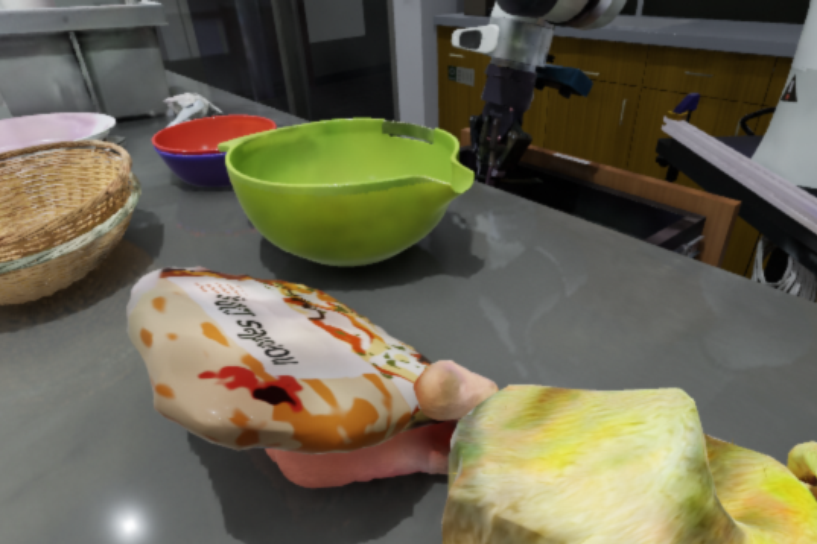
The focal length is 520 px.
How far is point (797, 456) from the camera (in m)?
0.210
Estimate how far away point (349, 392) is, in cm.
20.9
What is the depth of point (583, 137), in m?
2.298
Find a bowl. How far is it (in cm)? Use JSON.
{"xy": [210, 175], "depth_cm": 58.3}
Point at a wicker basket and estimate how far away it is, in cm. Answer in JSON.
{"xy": [76, 210], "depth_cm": 37.3}
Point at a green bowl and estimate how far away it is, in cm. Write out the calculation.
Location: (308, 202)
Opposite edges: (243, 209), (472, 171)
Span in pixels = √((472 − 243)² + (209 − 171)²) = 232 px
Physical span ≈ 17.3 cm
Depth = focal length × physical span ÷ span in pixels = 520 × 17.3 ÷ 232 = 38.8 cm
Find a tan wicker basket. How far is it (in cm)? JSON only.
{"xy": [69, 274], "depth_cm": 38.8}
